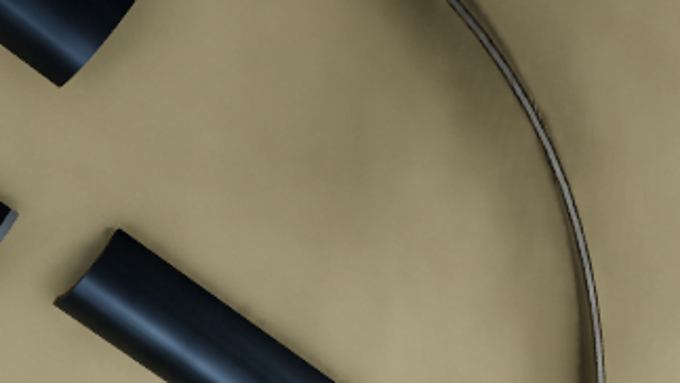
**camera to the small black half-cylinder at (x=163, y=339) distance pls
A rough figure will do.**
11 centimetres

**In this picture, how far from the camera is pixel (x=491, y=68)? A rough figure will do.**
10 centimetres

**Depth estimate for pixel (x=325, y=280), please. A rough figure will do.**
11 centimetres

